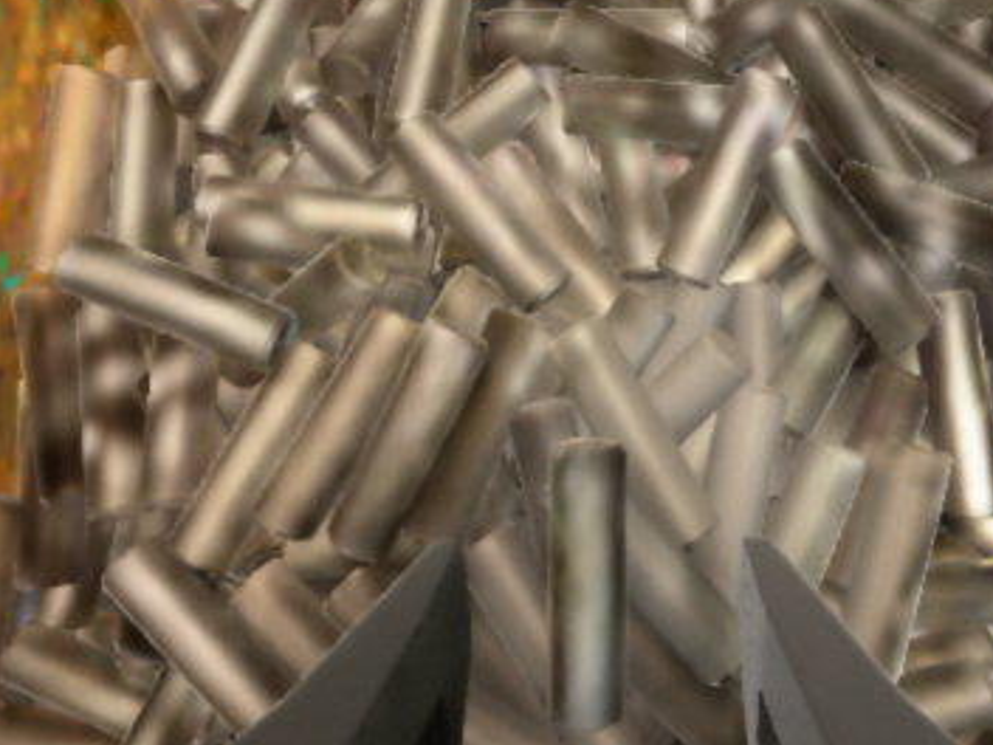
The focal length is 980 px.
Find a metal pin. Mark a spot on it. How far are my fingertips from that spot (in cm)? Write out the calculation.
Where the fingertips would meet: pixel (603, 584), depth ~ 10.5 cm
Metal pin: pixel (153, 303), depth ~ 13.7 cm
Forward = object depth - fingertip depth = 13.7 - 10.5 = 3.2 cm
Right of the fingertips ~ -6.3 cm
Down from the fingertips ~ -2.8 cm
Straight-line distance = sqrt(forward**2 + right**2 + down**2) = sqrt(3.2**2 + (-6.3)**2 + (-2.8)**2) = 7.6 cm
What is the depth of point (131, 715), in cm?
15.1
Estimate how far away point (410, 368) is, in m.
0.13
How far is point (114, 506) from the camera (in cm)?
14.2
